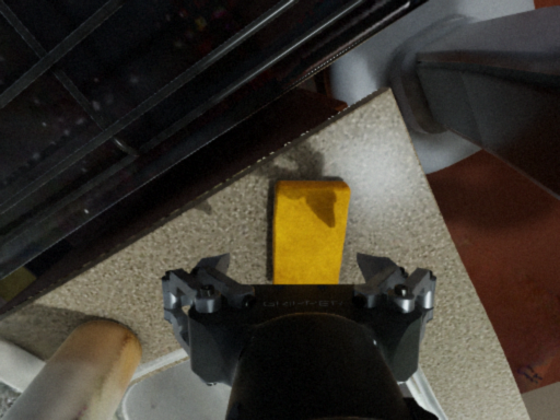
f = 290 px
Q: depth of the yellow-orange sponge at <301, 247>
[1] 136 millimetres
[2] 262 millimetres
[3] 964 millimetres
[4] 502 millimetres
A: [2]
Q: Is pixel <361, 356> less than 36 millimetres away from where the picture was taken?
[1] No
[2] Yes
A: [1]
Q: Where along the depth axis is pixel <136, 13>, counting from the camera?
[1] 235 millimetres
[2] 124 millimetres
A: [1]
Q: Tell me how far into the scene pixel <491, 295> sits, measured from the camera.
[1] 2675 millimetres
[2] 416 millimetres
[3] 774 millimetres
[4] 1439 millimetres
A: [4]
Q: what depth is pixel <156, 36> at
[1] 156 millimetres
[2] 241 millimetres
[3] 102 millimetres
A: [2]
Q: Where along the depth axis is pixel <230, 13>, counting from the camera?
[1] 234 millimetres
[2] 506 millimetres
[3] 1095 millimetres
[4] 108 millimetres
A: [1]
